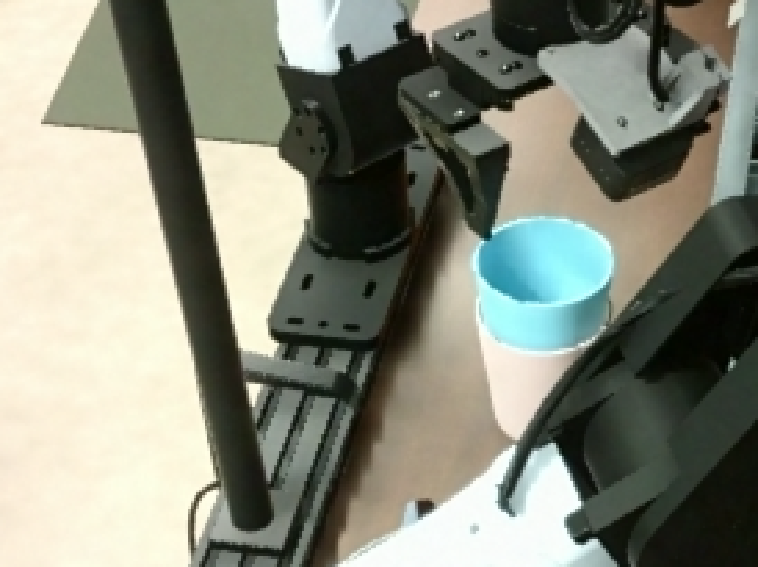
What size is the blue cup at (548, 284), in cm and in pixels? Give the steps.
Physical size ≈ 7.0 cm
Edge pixels: (479, 284), (611, 284)
Size in the image = 611 - 479 = 132 px
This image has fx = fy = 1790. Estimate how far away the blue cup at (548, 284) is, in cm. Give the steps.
Depth = focal length * physical size / size in the image = 1790 * 7.0 / 132 = 94.9 cm
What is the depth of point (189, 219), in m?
0.803
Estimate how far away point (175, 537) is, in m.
1.985
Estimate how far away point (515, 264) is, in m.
1.007
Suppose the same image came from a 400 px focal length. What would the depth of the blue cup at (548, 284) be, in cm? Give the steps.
Depth = focal length * physical size / size in the image = 400 * 7.0 / 132 = 21.2 cm
